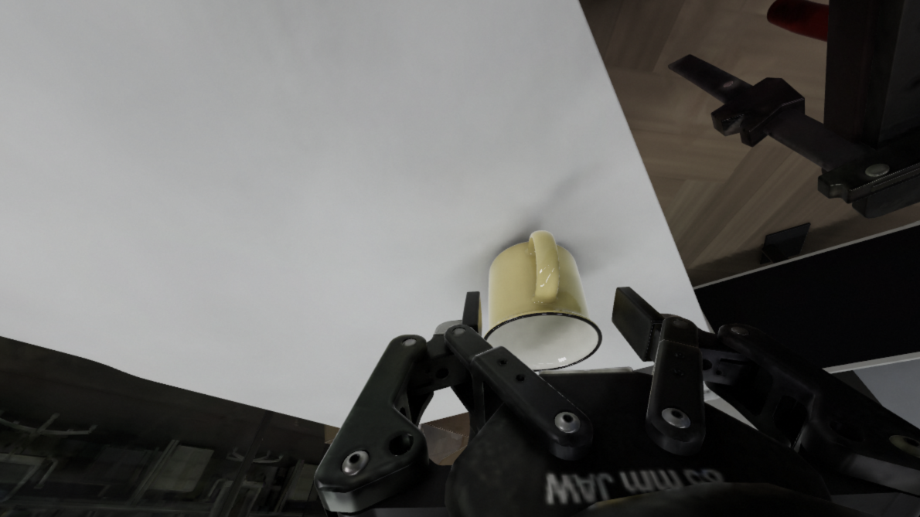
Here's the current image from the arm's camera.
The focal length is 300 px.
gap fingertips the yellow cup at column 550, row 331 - 5.2 inches.
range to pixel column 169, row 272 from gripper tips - 15.3 inches.
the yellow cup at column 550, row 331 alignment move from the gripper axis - Right: 1.1 inches, down: 3.3 inches.
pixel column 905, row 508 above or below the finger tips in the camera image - Below.
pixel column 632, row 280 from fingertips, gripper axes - Right: 4.7 inches, down: 1.8 inches, forward: 5.3 inches.
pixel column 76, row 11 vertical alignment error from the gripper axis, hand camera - Up: 5.7 inches.
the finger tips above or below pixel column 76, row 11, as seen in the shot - Below.
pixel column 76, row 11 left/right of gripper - Left.
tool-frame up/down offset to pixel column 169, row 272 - Down: 1.4 inches.
